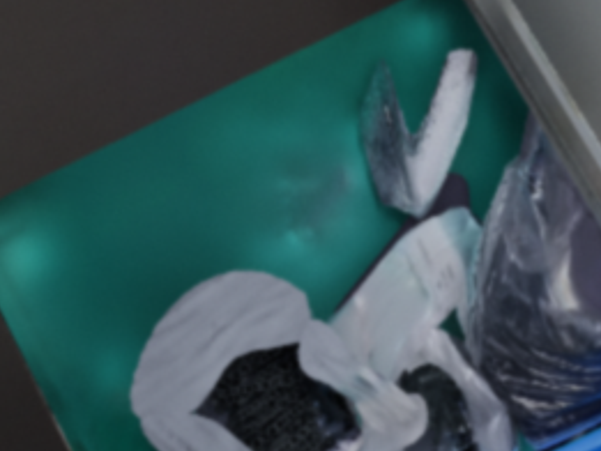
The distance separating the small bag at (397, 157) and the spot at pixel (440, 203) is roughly 0.06 m.
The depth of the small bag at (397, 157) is 3.20 m.
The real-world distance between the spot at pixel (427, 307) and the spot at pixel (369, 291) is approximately 0.05 m.
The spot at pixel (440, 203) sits 3.19 m from the camera.
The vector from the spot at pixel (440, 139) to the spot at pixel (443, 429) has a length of 0.27 m.
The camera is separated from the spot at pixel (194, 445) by 3.01 m.
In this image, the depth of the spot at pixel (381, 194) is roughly 3.21 m.
